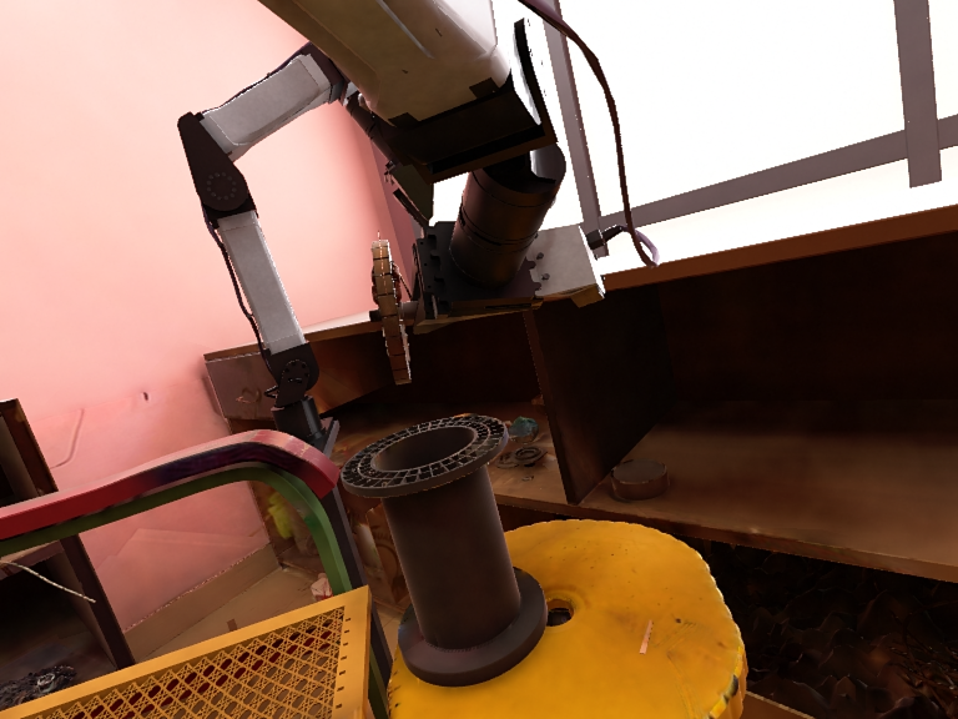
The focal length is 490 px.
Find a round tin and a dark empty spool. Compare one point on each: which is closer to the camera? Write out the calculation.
Round tin: at (649, 484), depth ≈ 70.0 cm
Dark empty spool: at (495, 628), depth ≈ 45.1 cm
Compare the depths: 45.1 < 70.0
Closer: dark empty spool
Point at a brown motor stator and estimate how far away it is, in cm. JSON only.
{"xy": [382, 276], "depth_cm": 38.0}
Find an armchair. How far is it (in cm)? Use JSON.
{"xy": [151, 683], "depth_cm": 49.1}
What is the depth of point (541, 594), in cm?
49.5
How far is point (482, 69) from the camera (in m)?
0.19
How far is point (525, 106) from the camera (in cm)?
22.5
